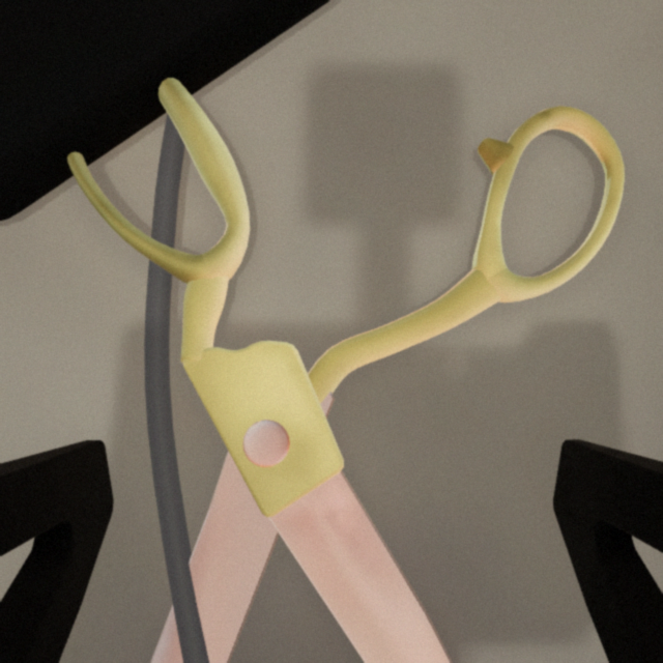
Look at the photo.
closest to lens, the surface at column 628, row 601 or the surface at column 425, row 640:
surface at column 628, row 601
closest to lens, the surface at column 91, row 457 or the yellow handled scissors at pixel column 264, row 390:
surface at column 91, row 457
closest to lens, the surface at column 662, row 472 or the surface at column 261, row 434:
surface at column 662, row 472
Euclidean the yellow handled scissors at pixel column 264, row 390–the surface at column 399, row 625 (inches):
2.4
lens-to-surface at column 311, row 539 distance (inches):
5.0
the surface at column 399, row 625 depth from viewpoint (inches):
4.9
